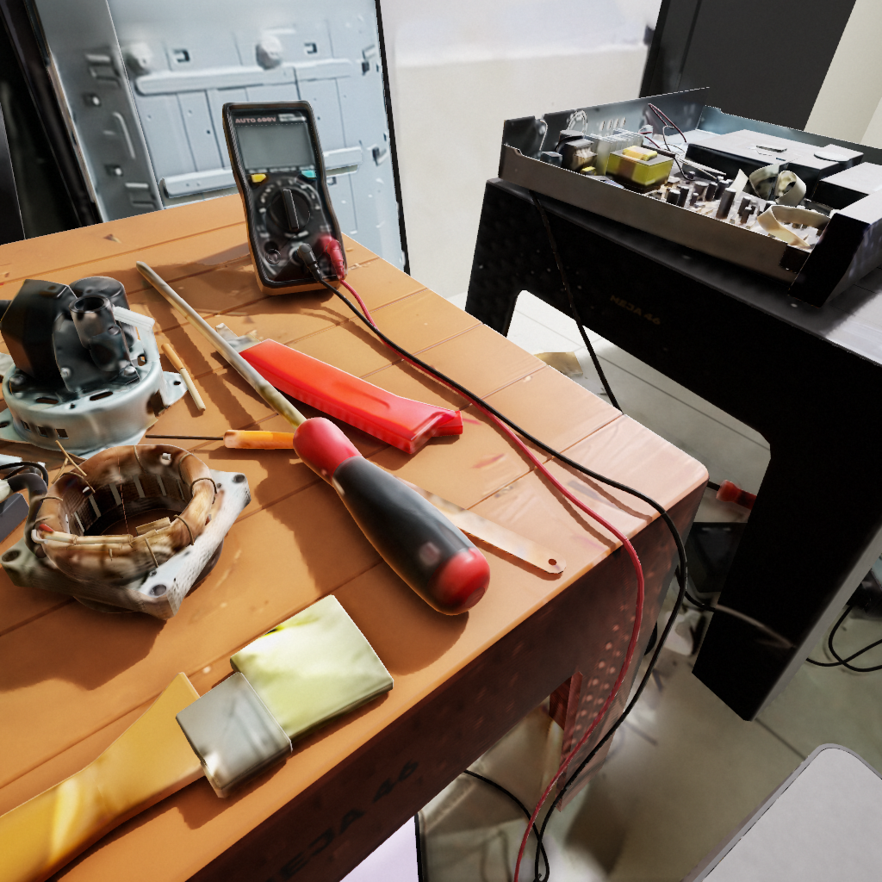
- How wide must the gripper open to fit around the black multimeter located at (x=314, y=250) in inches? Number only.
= 2.3
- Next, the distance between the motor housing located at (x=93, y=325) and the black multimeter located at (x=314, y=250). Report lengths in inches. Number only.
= 6.7
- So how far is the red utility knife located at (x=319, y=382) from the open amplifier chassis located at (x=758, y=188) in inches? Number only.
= 19.4
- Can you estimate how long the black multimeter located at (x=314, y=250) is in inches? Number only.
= 5.0
